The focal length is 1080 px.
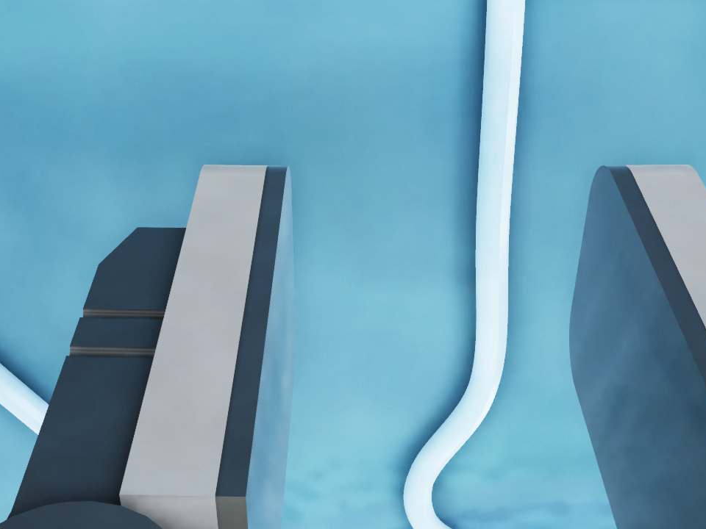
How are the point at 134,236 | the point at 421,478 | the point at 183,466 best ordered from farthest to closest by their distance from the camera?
the point at 421,478 > the point at 134,236 > the point at 183,466

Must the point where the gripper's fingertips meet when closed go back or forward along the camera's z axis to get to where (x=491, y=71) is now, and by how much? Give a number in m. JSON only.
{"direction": "forward", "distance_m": 0.022}

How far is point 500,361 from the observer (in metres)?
0.132

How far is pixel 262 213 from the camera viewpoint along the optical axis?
0.078 metres

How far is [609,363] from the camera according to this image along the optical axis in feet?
0.276

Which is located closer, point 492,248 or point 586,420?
point 586,420

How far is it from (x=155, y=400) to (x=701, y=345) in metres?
0.033

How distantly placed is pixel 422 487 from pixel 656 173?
7.2 cm

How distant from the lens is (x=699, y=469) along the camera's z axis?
0.211 feet

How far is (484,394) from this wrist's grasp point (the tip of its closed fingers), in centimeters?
5.0

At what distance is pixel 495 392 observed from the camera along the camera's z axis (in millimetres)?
135

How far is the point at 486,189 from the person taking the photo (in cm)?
11.7

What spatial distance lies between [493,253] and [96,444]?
67 mm

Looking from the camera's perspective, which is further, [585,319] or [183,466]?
[585,319]

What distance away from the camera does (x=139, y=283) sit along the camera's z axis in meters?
0.077

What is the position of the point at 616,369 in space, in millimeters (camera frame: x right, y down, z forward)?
(20, 8, 82)

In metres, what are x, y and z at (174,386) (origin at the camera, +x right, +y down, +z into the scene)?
(-0.010, 0.007, 0.063)

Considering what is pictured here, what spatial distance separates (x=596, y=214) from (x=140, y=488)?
0.047 metres

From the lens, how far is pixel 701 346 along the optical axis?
0.066 m

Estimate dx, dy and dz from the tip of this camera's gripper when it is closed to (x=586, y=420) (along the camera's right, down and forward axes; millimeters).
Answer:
(13, 10, 4)

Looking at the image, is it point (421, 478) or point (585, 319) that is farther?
point (421, 478)

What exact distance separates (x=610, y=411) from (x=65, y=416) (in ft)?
0.137

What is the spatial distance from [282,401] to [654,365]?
28mm

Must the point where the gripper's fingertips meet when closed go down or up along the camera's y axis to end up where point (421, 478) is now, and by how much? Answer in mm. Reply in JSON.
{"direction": "down", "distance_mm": 25}

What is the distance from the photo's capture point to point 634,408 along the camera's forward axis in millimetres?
78

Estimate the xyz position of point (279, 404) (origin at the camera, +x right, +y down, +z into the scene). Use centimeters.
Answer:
(-0.5, 1.0, 7.9)

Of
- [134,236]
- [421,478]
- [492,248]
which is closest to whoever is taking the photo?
[134,236]
